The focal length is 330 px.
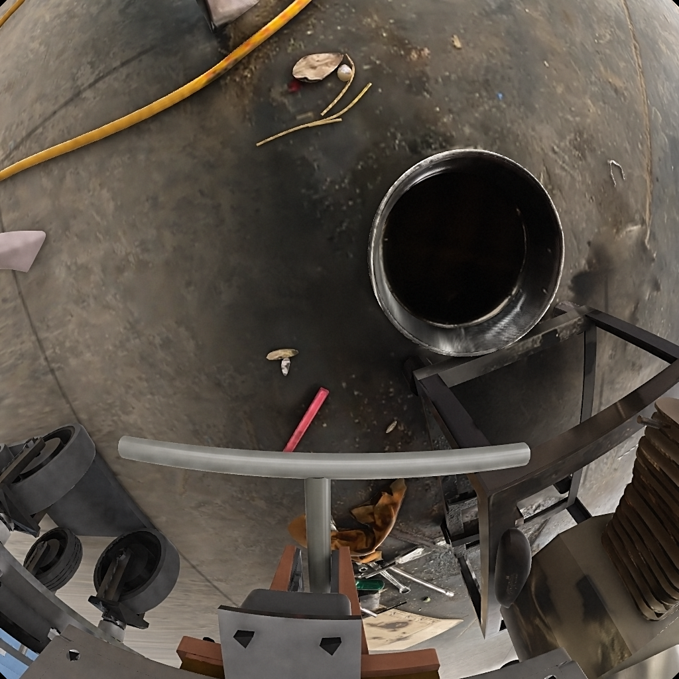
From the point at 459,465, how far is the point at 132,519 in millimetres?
650

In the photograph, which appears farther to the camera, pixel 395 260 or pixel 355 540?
pixel 355 540

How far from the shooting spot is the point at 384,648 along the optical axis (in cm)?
77.9

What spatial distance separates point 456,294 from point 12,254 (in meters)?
0.58

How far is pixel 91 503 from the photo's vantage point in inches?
18.29

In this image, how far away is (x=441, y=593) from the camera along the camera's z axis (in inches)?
25.03

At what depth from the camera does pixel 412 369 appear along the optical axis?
380 millimetres

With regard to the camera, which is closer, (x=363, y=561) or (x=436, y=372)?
(x=436, y=372)

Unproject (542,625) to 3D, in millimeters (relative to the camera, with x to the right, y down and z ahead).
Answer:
(155, 219, 146)

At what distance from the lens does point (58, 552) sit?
16.59 inches

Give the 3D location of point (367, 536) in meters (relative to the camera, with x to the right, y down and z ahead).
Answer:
(0.050, 0.352, 0.513)

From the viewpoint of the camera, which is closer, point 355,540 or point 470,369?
point 470,369

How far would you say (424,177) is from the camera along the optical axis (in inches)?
12.25

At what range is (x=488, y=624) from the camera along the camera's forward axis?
0.28 metres

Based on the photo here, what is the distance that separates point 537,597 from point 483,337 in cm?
28.0

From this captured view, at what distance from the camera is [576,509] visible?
0.45 meters

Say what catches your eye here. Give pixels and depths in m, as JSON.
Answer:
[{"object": "black metal engine stand", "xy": [602, 433], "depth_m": 0.179}, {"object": "yellow hose", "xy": [290, 12], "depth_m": 0.247}, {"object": "orange rag", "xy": [366, 513], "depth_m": 0.500}]
